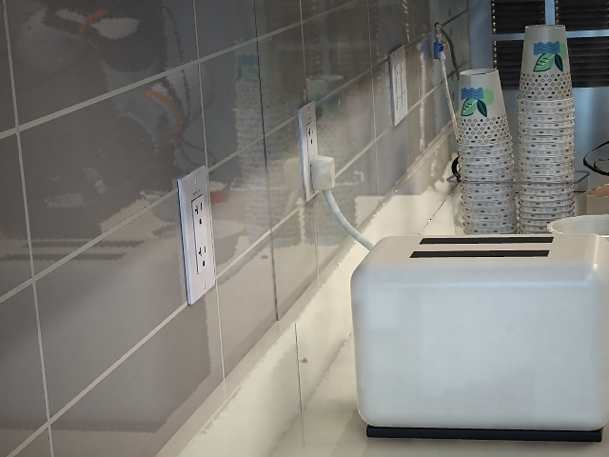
Q1. How far back from the lens is the power cord at [343, 224]?
A1. 1.77m

Q2. How much distance lies between the toaster at [546, 301] and the power cord at [343, 224], point to point?
A2. 0.37m

Q3. How far is the point at [325, 309] away from the point at [576, 153]?
A3. 1.07m

